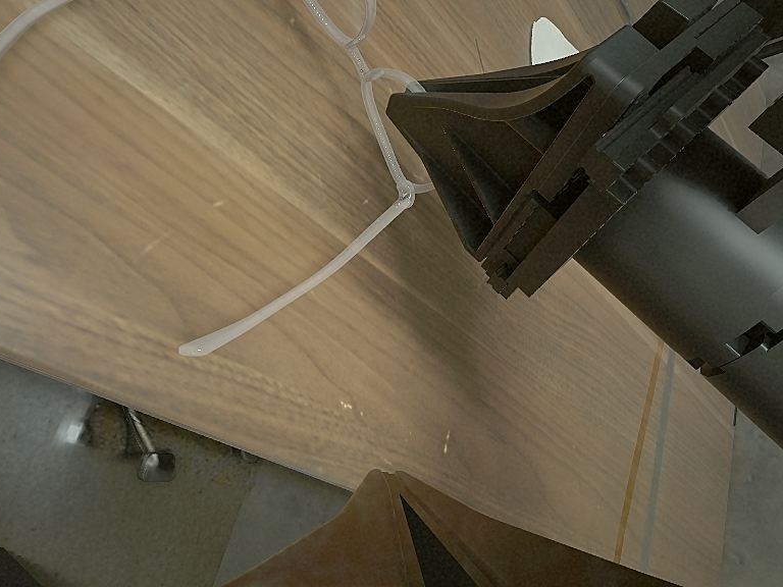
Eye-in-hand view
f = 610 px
Q: right of the claw: point 285,51? Answer yes or no.
A: No
Q: right of the claw: point 444,284? Answer yes or no.
A: Yes
Q: right of the claw: point 185,52? Answer yes or no.
A: No
Q: Can you confirm the jaws are lined up with the clear glasses at 343,14 to within 1 inch? Answer yes or no.
A: No
Q: Give the along-axis distance from the fingertip plane to the clear glasses at 343,14. (in inches) Leave out the unit.
A: 8.8
